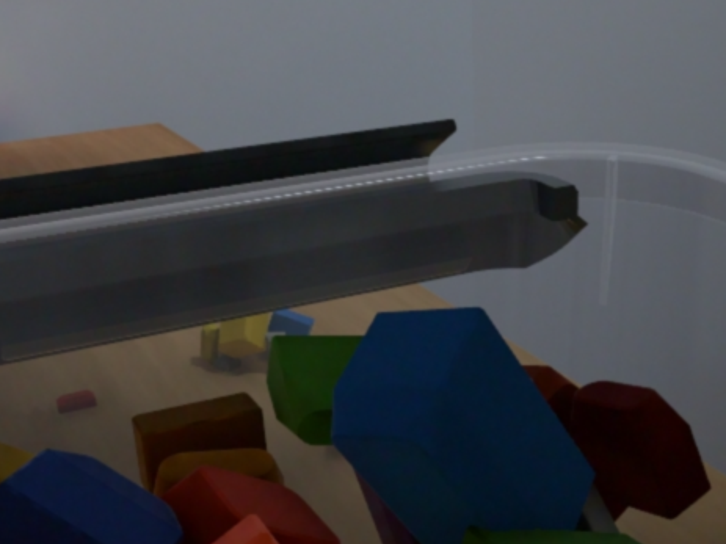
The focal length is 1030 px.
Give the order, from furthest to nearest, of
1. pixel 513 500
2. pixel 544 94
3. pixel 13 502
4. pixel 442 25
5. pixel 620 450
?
pixel 544 94, pixel 442 25, pixel 620 450, pixel 513 500, pixel 13 502

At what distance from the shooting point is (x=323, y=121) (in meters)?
0.947

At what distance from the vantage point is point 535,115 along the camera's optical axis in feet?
3.461

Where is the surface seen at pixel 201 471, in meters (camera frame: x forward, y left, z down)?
(0.134, 0.021, 0.026)

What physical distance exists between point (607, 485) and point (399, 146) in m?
0.074

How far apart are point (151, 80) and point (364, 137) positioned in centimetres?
71.2

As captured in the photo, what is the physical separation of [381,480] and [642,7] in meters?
1.030

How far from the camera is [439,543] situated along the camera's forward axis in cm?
14.7

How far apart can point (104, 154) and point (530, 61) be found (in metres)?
0.464

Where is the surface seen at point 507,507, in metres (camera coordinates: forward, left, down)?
(0.138, -0.020, 0.032)

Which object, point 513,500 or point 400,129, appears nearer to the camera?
point 513,500

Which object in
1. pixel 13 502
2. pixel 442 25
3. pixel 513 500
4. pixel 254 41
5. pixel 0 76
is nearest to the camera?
pixel 13 502

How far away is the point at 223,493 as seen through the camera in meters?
0.130

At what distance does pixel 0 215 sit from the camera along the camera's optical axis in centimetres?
17.9

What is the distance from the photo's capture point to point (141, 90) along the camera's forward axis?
863 mm

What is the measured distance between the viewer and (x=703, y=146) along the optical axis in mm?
1178

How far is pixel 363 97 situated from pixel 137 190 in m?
0.790

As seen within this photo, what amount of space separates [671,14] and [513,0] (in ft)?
0.688

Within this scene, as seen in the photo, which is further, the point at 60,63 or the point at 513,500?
the point at 60,63

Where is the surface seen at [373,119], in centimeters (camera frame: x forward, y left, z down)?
(97.1, -1.1, -14.3)

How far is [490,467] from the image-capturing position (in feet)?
0.444

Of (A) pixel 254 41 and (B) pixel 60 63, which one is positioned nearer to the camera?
(B) pixel 60 63

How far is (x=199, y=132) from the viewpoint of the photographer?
35.30 inches
